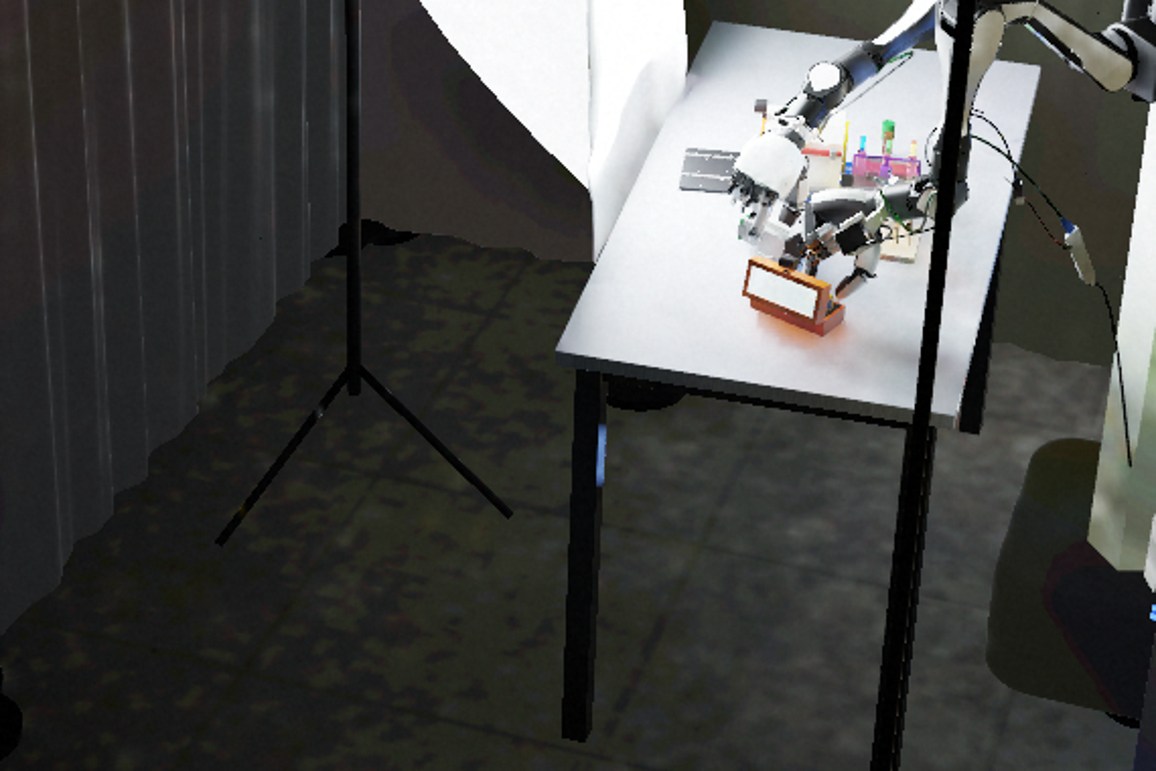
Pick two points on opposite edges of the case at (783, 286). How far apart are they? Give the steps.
Physical span ≈ 16.0 cm
Endpoints: (746, 272), (845, 311)
Span in pixels = √((845 - 746)² + (311 - 272)²) = 106 px
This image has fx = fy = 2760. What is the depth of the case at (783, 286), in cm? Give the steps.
Depth = focal length · physical span / span in pixels = 2760 · 16.0 / 106 = 416.6 cm
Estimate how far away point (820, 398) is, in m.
3.976
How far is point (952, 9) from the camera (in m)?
3.885
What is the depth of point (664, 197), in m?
4.467
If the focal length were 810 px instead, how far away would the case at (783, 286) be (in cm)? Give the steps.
Depth = focal length · physical span / span in pixels = 810 · 16.0 / 106 = 122.3 cm
